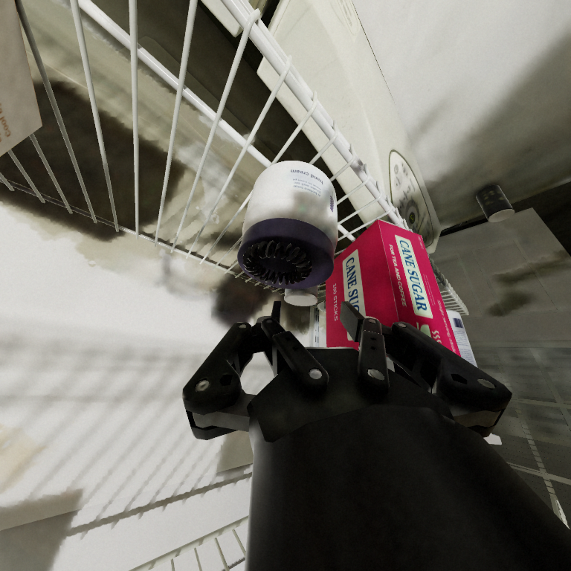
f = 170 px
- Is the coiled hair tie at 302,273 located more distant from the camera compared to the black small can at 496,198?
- no
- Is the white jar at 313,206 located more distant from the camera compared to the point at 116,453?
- no
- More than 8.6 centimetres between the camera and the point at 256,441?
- no
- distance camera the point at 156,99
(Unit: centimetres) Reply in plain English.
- The point at 156,99 is at a depth of 40.4 centimetres.
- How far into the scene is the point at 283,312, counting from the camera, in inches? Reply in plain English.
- Seen from the camera, the point at 283,312 lies at a depth of 18.6 inches.
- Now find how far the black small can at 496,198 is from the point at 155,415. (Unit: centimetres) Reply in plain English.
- The vector from the point at 155,415 to the black small can at 496,198 has a length of 84.3 centimetres.
